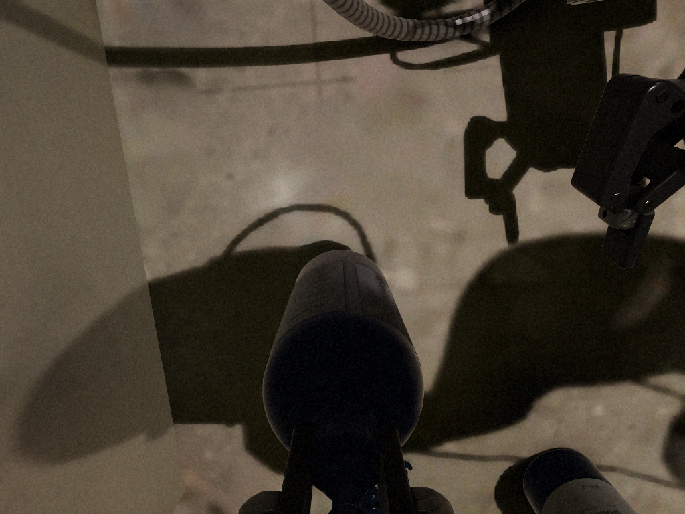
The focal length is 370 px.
Please estimate how far the pump bottle at pixel (360, 322) lies ahead of the gripper tips along its pointing axis. [centimetres]
The pump bottle at pixel (360, 322): 2.5 cm.
How far forward along the approach axis does the silver shower hose sit relative to the gripper's fingertips? [centimetres]
Approximately 12.0 cm.
How much higher or lower than the tool line is the pump bottle at pixel (360, 322), as seen by the wrist camera? [centimetres]
Roughly 3.6 cm up.
how much up/down does the arm need to go, in the gripper's frame, to face the silver shower hose straight on
[centimetres]
A correction of 18.3 cm up.
